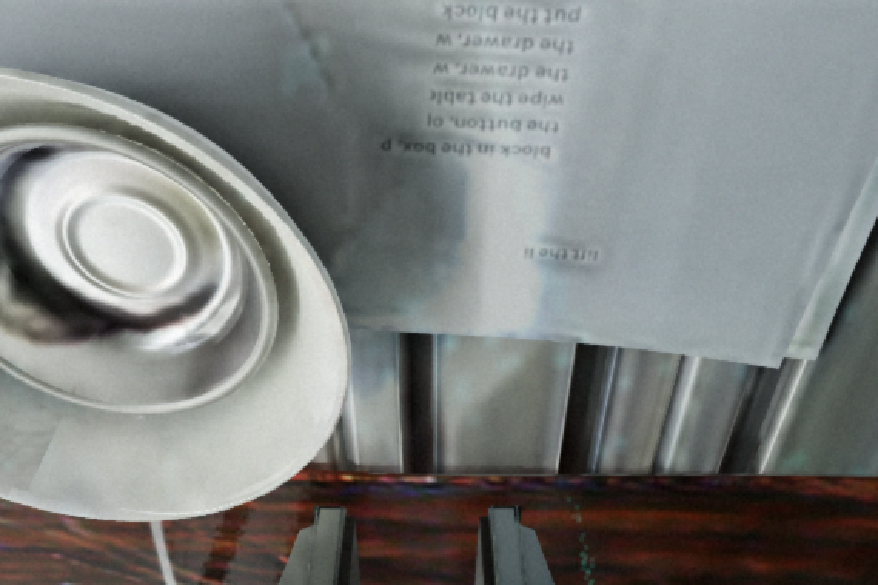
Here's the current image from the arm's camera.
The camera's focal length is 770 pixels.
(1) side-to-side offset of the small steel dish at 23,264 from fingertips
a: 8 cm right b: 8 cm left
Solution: b
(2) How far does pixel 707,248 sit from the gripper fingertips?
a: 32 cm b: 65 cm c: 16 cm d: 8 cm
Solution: d
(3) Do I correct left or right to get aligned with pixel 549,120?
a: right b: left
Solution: a
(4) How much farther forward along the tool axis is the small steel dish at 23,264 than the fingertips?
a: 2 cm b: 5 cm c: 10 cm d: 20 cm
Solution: b
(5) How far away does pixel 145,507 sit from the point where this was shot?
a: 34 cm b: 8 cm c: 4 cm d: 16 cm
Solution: d
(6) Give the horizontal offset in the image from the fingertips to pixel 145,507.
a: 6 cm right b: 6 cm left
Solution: b
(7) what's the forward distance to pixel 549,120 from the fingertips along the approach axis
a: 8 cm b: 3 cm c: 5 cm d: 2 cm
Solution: c
